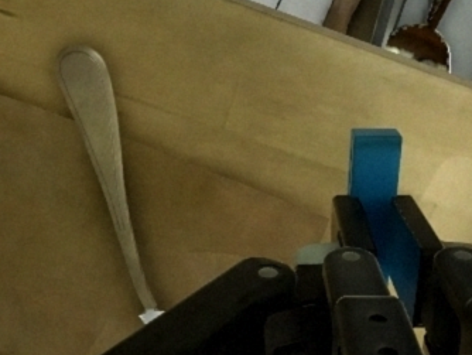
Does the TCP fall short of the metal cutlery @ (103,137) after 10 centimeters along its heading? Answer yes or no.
no

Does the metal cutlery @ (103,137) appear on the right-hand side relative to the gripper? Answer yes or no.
no

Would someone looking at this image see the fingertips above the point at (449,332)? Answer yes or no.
Yes.

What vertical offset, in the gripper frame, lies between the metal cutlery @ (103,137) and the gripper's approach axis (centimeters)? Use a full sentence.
On the wrist cam picture, the metal cutlery @ (103,137) is away from where the fingers aim, vertically, by 0.9 centimeters up.

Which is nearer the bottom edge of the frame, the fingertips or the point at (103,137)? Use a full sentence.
The fingertips are closer to the bottom edge than the point at (103,137).

